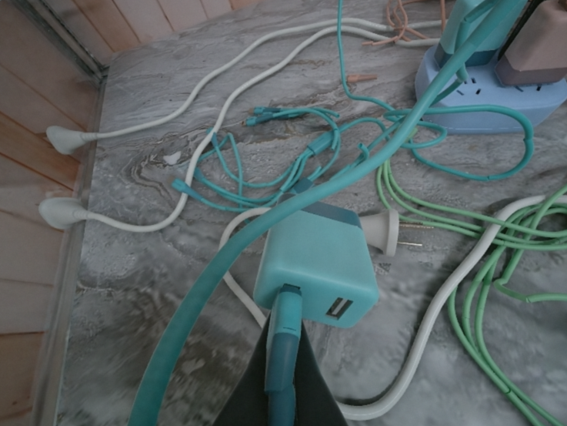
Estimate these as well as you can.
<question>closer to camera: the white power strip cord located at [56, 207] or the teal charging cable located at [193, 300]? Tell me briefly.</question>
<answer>It's the teal charging cable.</answer>
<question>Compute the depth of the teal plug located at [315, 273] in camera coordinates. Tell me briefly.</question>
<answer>About 2.7 in from the camera.</answer>
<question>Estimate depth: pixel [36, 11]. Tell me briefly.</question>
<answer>Somewhere near 13.1 in.</answer>
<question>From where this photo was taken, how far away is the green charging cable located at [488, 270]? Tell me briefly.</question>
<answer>5.5 in, roughly.</answer>
